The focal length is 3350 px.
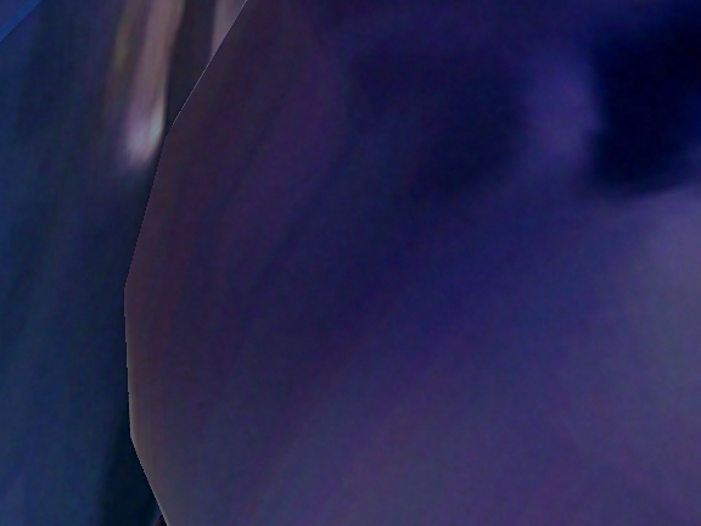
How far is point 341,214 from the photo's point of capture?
41.79 inches

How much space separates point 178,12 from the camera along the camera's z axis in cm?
120.0

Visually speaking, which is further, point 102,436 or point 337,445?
point 102,436

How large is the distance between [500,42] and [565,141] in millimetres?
53

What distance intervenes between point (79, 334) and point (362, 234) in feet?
0.710

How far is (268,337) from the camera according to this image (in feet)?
3.543

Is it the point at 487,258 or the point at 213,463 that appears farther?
the point at 213,463

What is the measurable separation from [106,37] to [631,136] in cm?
20.5

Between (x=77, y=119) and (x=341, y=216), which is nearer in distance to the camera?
(x=341, y=216)

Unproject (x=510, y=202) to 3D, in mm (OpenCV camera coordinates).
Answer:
(49, -18, 1025)

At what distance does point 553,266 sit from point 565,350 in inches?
1.30

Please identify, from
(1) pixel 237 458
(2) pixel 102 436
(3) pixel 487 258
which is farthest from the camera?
(2) pixel 102 436

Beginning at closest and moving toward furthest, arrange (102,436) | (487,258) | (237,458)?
1. (487,258)
2. (237,458)
3. (102,436)

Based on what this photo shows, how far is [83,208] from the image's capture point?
1.191 metres

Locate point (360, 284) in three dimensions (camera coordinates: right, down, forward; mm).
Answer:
(3, 7, 1047)

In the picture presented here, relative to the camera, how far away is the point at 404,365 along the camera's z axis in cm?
102.3

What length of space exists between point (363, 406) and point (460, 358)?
1.80 inches

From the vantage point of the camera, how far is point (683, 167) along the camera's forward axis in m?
1.028

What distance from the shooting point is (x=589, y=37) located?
1.078 metres

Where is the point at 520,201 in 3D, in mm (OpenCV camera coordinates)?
(52, -19, 1025)

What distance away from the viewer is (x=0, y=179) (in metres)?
1.111

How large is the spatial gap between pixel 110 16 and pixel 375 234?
0.498 ft

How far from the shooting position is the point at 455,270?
1015 millimetres
